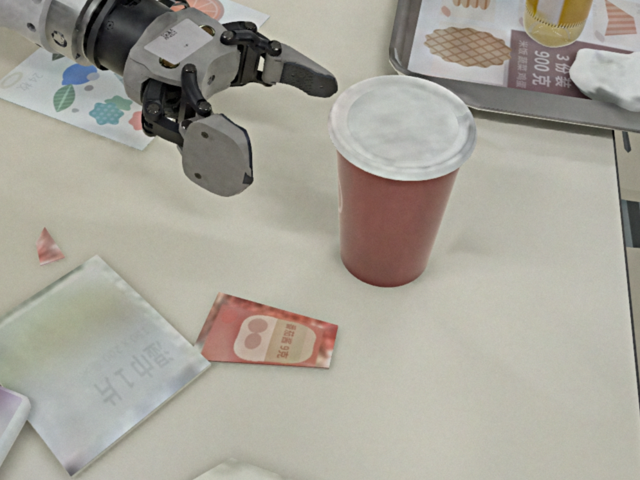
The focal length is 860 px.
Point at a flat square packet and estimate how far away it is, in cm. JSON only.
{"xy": [119, 352], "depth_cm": 51.8}
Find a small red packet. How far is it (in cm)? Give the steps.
Pixel: (237, 339)
Edge pixels: (203, 324), (331, 359)
Apparent size = √((331 − 203)² + (359 − 324)²) = 133 px
True size ≈ 8.4 cm
Depth = focal length × true size ÷ apparent size = 860 × 8.4 ÷ 133 = 54.3 cm
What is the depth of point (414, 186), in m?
0.504
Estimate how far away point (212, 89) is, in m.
0.592
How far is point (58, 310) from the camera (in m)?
0.537
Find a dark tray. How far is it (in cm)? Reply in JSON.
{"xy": [495, 94], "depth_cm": 71.1}
